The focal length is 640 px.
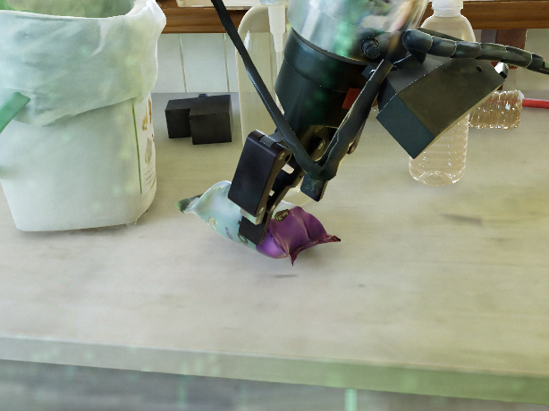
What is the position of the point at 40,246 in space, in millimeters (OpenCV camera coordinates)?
(-230, 40, 632)

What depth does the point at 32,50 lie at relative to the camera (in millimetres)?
526

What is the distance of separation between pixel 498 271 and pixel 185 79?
2.328ft

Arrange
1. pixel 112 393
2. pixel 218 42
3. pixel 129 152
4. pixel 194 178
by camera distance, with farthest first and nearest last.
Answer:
pixel 218 42, pixel 194 178, pixel 129 152, pixel 112 393

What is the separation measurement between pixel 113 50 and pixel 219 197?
0.15m

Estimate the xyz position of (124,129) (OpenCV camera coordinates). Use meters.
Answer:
(-0.140, -0.072, 0.602)

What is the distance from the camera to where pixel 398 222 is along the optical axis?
629 millimetres

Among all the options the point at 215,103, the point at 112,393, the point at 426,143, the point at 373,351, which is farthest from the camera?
the point at 215,103

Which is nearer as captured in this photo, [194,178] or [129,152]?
[129,152]

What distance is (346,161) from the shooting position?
774 mm

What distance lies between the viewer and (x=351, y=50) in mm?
407

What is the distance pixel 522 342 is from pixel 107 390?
33.9cm

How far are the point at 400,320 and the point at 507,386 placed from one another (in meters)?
0.09

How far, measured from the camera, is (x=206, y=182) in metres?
0.74

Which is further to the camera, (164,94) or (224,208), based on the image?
(164,94)

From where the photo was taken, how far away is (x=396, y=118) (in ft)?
1.25

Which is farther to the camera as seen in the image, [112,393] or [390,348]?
[112,393]

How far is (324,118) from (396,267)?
17.5 centimetres

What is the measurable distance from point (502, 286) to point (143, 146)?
1.181 ft

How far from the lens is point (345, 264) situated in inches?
22.34

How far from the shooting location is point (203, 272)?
0.57 meters

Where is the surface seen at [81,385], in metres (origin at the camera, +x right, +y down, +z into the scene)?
(-0.166, 0.156, 0.554)

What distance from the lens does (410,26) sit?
16.17 inches
